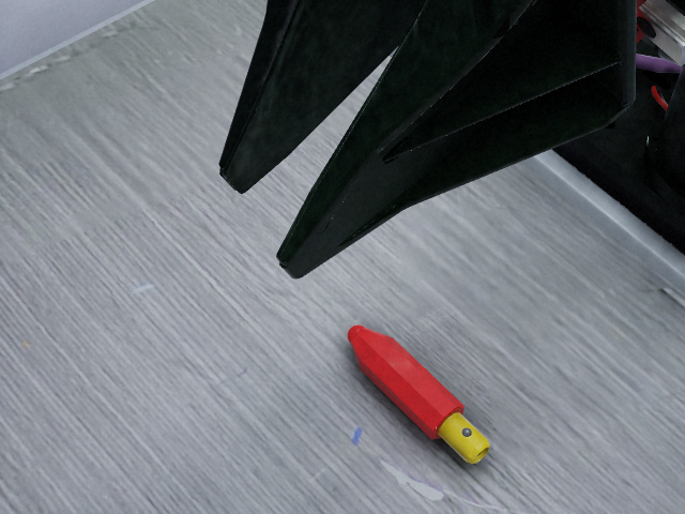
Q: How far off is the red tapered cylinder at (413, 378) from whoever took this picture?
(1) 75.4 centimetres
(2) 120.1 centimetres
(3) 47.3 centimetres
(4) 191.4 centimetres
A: 3
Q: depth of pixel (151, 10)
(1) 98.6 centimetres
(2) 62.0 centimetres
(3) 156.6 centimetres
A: 2
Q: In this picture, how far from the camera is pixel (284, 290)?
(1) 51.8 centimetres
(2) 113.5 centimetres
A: 1
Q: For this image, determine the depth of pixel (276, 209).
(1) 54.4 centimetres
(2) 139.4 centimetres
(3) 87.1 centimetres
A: 1
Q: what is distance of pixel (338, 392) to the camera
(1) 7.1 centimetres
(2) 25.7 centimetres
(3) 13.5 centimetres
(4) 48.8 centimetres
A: 4
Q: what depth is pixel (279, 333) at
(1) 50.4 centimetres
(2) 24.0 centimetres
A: 1
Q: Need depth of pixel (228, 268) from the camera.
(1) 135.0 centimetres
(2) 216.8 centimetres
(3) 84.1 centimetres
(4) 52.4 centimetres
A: 4
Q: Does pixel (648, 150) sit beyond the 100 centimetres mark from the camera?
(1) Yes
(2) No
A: 2
